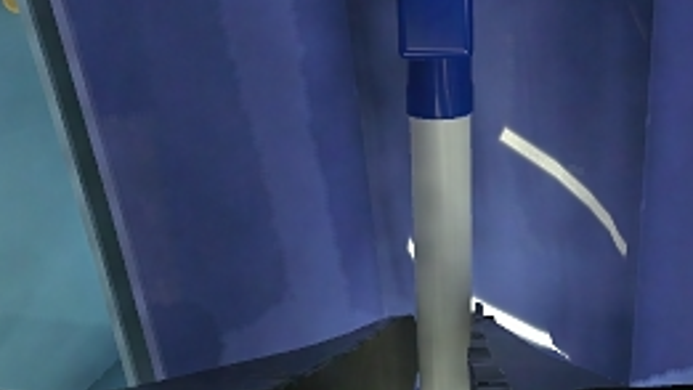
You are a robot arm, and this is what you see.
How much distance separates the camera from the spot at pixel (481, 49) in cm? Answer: 11.6
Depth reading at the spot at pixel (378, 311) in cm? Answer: 15.7
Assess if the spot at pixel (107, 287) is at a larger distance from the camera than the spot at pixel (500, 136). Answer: no
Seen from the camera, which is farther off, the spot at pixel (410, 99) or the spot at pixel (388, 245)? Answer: spot at pixel (388, 245)
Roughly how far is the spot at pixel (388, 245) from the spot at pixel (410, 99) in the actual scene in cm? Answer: 7.1
